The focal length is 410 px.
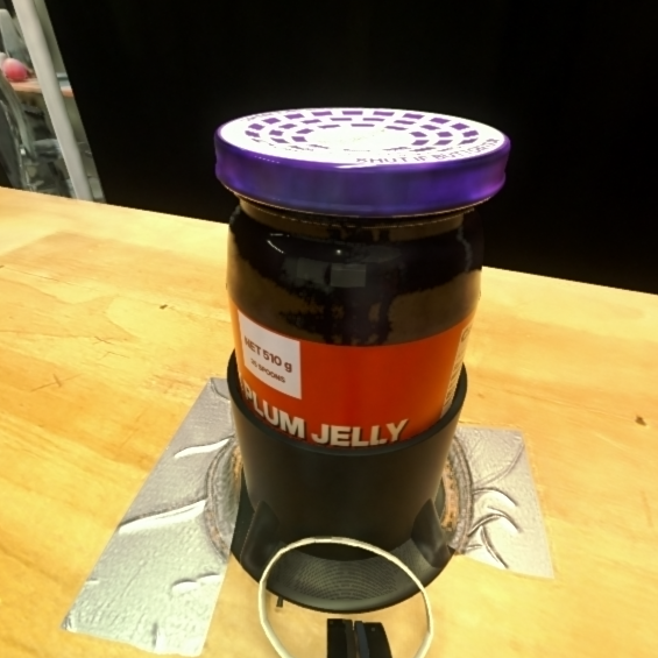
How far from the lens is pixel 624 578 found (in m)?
0.142

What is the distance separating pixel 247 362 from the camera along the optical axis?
109 mm

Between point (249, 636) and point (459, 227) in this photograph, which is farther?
point (249, 636)

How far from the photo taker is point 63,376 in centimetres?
22.7

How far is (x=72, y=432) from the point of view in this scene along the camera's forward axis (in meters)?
0.194

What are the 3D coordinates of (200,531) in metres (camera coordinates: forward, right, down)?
(0.154, -0.050, 0.080)

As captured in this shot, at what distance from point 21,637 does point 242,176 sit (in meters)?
0.159

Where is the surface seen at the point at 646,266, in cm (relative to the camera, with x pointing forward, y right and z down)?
(52.9, 40.6, -7.7)

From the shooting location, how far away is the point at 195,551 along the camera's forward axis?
0.148m

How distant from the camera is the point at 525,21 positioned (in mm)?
494

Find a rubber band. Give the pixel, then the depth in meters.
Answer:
(379,551), 0.125 meters

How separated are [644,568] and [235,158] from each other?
0.630ft

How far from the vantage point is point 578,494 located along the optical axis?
170 mm

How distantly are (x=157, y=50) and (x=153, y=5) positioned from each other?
0.165 ft

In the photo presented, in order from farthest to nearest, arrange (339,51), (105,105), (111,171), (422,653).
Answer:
1. (111,171)
2. (105,105)
3. (339,51)
4. (422,653)

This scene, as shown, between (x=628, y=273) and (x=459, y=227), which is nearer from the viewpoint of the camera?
(x=459, y=227)

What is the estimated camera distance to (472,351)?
0.250 m

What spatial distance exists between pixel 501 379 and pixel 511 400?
0.054 ft
